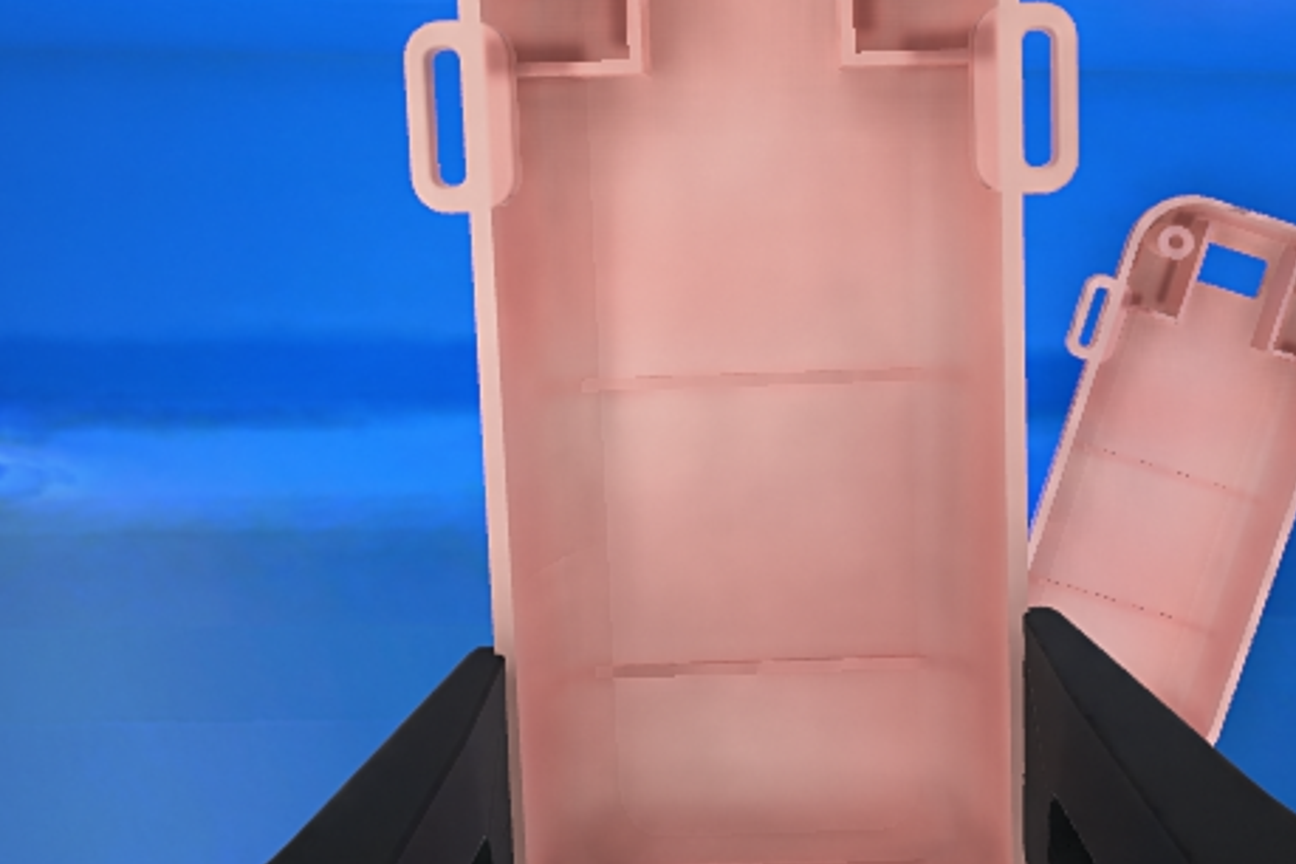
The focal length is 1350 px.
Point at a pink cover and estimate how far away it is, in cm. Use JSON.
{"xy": [825, 602], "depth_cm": 11.5}
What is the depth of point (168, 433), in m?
0.232
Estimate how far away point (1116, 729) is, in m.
0.085
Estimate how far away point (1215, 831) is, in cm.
7.2
